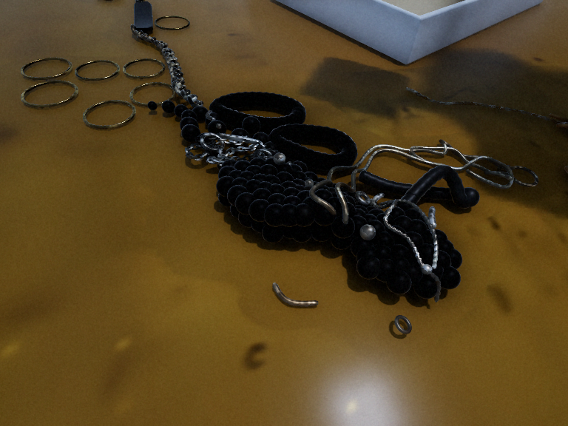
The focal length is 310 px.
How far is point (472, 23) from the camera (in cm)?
20.6
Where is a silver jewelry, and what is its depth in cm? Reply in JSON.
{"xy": [401, 150], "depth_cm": 12.5}
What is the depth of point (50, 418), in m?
0.06
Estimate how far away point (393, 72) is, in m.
0.17
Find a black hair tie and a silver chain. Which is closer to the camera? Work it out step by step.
Black hair tie: pixel (344, 144), depth ≈ 11.9 cm
Silver chain: pixel (140, 21), depth ≈ 18.0 cm
Comparison: 11.9 < 18.0
Closer to the camera: black hair tie
